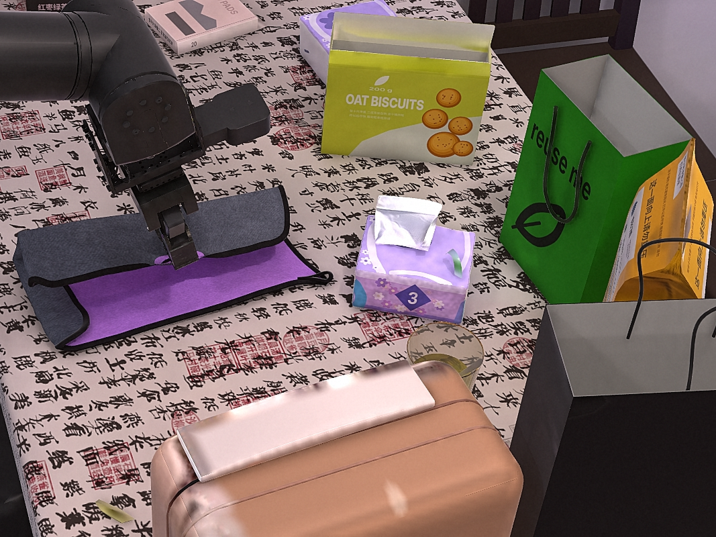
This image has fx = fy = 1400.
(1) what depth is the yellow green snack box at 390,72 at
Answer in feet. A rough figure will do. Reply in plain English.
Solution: Around 6 feet.
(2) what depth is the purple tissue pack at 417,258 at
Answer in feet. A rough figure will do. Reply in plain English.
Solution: Around 5 feet.
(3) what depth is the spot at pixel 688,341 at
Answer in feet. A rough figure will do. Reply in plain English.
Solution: Around 4 feet.
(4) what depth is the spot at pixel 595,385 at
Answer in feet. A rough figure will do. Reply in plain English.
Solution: Around 4 feet.
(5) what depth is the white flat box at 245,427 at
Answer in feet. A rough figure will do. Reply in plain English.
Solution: Around 4 feet.
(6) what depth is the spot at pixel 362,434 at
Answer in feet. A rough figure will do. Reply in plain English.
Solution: Around 4 feet.
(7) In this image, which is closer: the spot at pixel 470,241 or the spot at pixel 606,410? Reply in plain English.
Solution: The spot at pixel 606,410.
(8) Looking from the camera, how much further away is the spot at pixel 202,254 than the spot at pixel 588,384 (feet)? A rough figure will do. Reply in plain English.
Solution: I'd say 1 foot.
